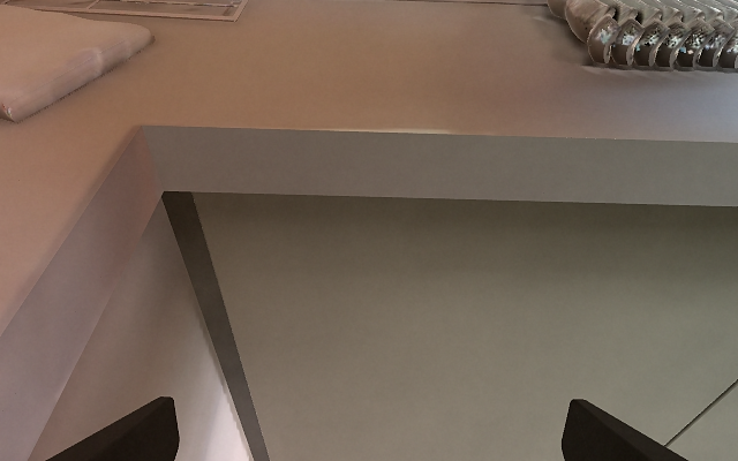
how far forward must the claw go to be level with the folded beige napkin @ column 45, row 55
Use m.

0.177 metres

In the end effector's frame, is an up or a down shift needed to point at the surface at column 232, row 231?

down

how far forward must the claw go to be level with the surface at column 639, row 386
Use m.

0.288 metres

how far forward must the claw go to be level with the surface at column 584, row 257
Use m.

0.218 metres

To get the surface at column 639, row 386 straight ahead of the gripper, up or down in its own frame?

down

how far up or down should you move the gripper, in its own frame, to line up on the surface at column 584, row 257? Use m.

down by 0.057 metres

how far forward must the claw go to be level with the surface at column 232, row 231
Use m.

0.206 metres

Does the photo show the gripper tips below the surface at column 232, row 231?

yes

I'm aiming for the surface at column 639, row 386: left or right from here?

right

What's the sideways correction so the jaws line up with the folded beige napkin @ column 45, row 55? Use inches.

left by 6.8 inches

